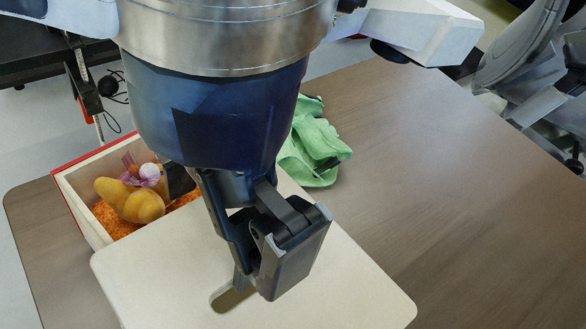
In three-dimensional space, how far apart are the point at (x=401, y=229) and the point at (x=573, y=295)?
From the point at (x=401, y=229) to the point at (x=573, y=295) it is 18.8 cm.
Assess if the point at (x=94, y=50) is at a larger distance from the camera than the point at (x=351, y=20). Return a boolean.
true
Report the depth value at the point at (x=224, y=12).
Judging by eye, the point at (x=224, y=12) is 10.3 cm from the camera.
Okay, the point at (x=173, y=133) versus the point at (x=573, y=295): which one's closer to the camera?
Between the point at (x=173, y=133) and the point at (x=573, y=295), the lens is nearest to the point at (x=173, y=133).
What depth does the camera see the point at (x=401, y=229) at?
The camera sees the point at (x=401, y=229) at a depth of 46.3 cm.
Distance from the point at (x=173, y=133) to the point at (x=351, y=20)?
In the real scene, the point at (x=351, y=20) and the point at (x=173, y=133) are separated by 8.2 cm, point to point.
